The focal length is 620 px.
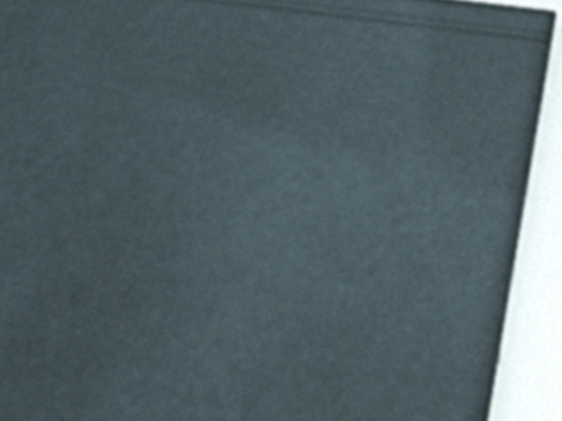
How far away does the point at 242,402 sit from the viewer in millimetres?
160

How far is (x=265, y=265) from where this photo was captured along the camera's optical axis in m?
0.186

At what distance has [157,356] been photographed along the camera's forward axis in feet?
0.575

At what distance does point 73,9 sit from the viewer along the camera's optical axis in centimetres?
28.2

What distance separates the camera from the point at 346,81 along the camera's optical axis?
8.96 inches

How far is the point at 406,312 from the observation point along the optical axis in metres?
0.165

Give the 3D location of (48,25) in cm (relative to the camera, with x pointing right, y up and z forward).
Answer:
(-7.6, 6.3, 27.8)

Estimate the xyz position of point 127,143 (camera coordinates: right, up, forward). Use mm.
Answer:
(-43, 18, 230)

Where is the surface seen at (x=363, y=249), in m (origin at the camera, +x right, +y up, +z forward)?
(0.025, -0.011, 0.181)

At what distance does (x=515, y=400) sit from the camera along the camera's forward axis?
146 millimetres

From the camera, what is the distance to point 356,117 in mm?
216

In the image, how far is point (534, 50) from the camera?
0.718 feet
